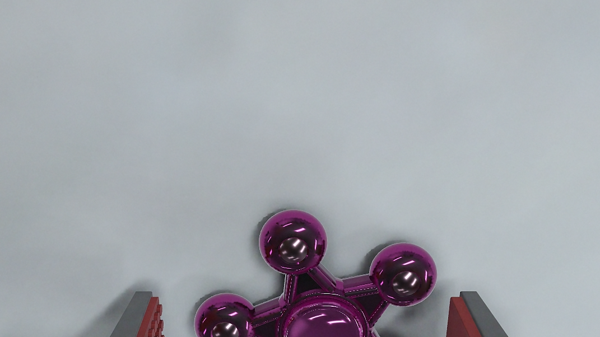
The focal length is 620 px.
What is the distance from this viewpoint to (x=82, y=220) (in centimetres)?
18.3

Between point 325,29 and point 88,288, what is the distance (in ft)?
0.348

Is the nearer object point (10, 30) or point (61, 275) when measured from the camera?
point (10, 30)

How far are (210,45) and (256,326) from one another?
82mm

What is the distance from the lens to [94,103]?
0.560 ft

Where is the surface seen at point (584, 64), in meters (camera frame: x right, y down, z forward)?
(0.077, -0.028, 0.170)

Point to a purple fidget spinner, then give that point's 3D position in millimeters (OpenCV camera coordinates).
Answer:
[321,308], at (6, 40, 178)

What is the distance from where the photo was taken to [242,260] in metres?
0.188

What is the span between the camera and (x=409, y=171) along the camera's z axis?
0.589 feet

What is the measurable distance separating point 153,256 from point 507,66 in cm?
11.5

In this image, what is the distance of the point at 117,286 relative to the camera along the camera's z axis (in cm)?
19.0

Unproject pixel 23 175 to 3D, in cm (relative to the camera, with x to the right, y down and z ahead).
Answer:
(-8.0, 0.2, 17.7)

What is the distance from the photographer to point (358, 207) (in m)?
0.183

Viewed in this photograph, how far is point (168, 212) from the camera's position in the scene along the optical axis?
0.598 ft

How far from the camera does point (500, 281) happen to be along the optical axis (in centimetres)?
19.2

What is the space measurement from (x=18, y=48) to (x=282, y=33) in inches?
2.79
